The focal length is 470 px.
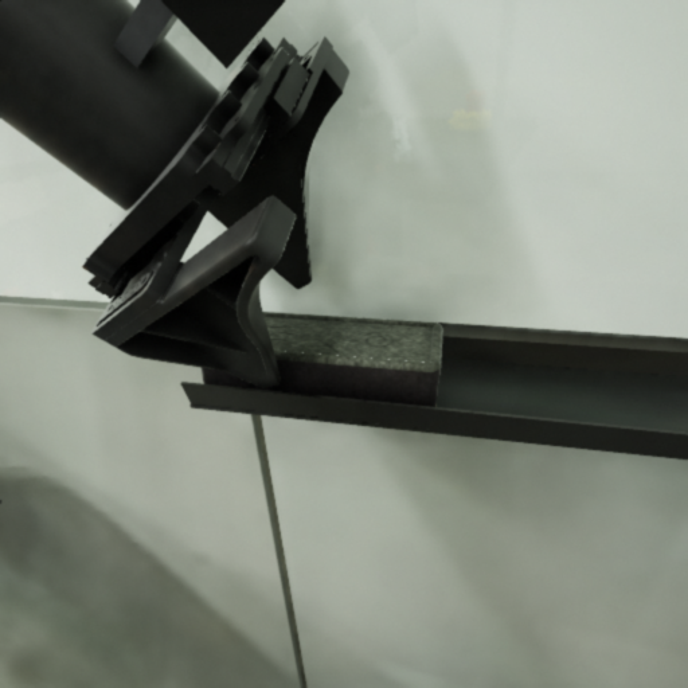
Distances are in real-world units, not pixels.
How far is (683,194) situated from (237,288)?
21.7 cm

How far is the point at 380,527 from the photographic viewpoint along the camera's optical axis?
39.6 cm

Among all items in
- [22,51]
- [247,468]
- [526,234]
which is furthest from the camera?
[247,468]

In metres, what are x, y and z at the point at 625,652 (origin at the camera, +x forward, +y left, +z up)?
(0.412, -0.245, -0.268)

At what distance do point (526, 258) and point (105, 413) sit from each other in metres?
0.344

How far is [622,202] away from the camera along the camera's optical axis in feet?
0.773

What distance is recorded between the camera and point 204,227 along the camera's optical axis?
11.43 inches

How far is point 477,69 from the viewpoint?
0.722ft

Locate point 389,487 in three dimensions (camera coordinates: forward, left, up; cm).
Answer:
(37.0, -3.5, -11.2)

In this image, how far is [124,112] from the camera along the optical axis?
0.147 metres

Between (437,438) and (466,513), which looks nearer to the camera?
(437,438)

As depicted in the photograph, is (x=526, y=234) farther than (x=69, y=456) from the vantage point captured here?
No

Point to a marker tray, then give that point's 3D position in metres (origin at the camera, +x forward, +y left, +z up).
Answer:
(519, 406), at (0.246, -0.091, -0.032)

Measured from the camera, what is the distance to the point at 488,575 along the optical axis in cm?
39.9

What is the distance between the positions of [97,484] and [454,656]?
38.7 centimetres

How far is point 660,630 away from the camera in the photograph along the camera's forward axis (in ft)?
1.276

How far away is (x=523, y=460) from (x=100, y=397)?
33.1 centimetres

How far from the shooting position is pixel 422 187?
0.252 m
